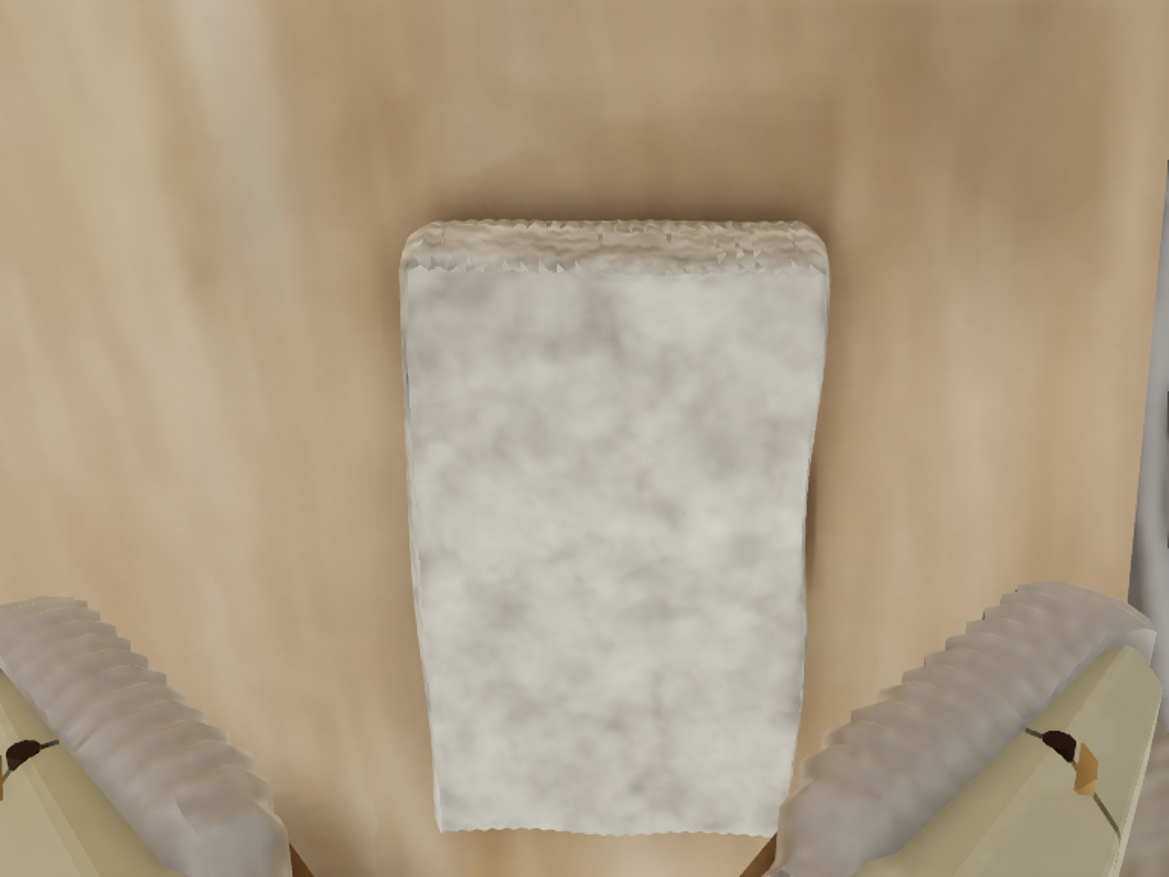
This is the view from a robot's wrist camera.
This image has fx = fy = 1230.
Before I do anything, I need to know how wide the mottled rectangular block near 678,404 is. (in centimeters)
6 centimeters
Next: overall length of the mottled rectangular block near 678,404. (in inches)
4 inches
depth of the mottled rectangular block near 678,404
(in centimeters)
19 centimeters
